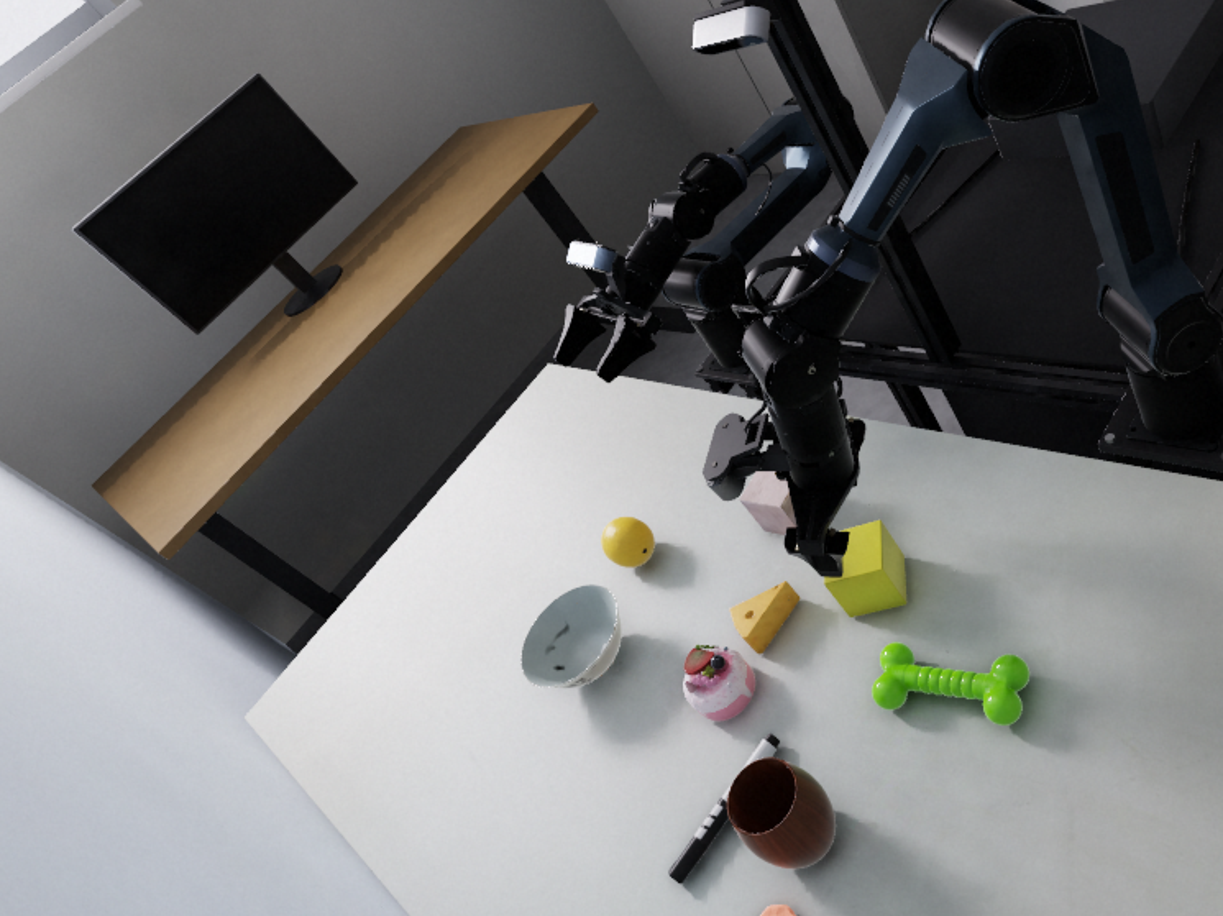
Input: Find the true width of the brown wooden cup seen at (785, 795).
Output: About 92 millimetres
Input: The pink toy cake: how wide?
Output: About 70 millimetres
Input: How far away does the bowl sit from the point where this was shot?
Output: About 1060 millimetres
